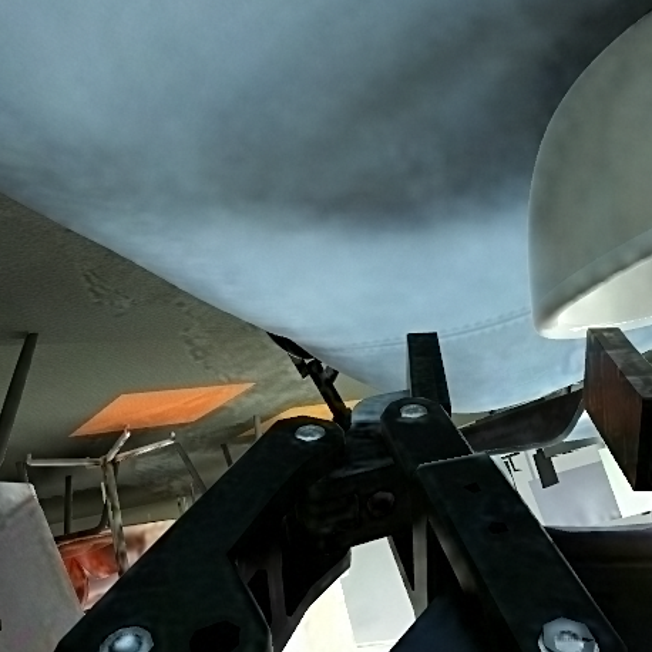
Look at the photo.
Depth of the spot at pixel (293,496) from the viewer? Round it.
11 centimetres
Camera distance of the spot at pixel (54,111)? Round it.
14 centimetres
The spot at pixel (600,306) closer than the spot at pixel (217,40)? (Y/N)
N
How far into the scene is the spot at pixel (490,503), counting from the camera? Round it.
9 centimetres
